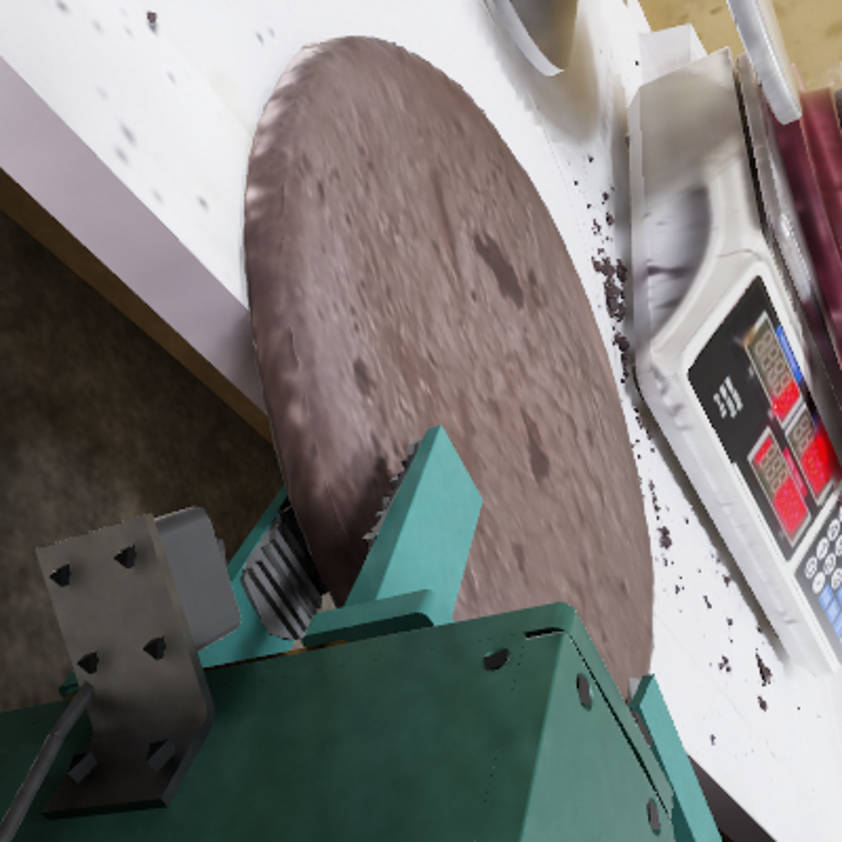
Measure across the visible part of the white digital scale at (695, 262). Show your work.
Actual span ~ 43.0 cm
Edge pixels: (646, 82), (841, 664)
Span in pixels = sqrt((841 - 646)**2 + (664 - 82)**2) = 614 px
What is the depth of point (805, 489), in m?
0.609
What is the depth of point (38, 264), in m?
1.317
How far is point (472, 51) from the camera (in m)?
0.466
